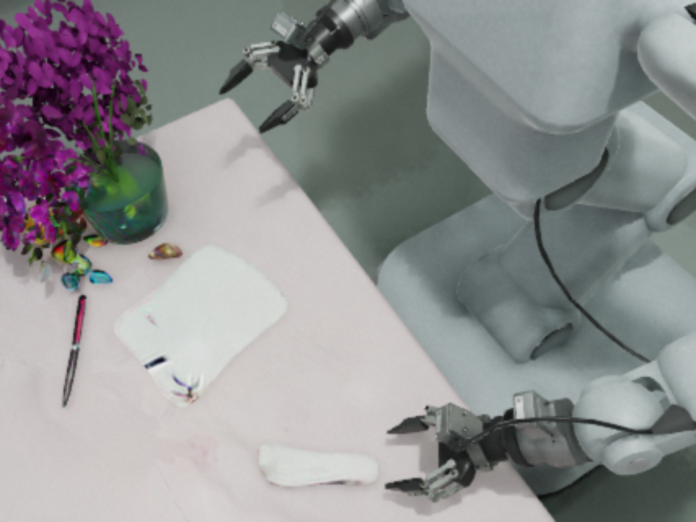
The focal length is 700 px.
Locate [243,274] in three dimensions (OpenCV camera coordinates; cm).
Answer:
(-17.7, 2.3, 117.6)

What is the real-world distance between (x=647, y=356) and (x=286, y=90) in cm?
135.8

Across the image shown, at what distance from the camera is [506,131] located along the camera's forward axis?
30.26 inches

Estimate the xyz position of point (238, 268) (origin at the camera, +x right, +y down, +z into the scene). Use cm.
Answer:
(-18.6, 1.2, 118.4)

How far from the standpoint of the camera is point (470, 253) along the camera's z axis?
1.47 metres

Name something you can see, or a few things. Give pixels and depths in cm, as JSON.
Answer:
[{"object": "white sheet", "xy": [175, 325], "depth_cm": 112.4}, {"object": "slim black-red rod", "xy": [80, 314], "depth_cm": 113.7}, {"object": "purple flower vase", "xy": [113, 193], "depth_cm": 119.3}, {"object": "long off-white slab", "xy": [277, 472], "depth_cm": 97.5}]

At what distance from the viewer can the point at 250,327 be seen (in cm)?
111.6

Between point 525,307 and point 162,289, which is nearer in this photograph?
point 162,289

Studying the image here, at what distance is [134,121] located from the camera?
4.056 ft

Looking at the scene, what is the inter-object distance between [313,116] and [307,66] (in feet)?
3.84

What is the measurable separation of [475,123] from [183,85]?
1.62m

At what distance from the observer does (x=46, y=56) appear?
1055mm

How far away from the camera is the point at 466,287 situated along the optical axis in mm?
1353

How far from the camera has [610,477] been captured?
57.80 inches

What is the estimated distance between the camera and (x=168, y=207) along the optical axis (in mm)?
1263

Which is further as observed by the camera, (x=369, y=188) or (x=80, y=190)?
(x=369, y=188)

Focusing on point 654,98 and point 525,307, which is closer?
point 525,307

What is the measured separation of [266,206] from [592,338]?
0.67 metres
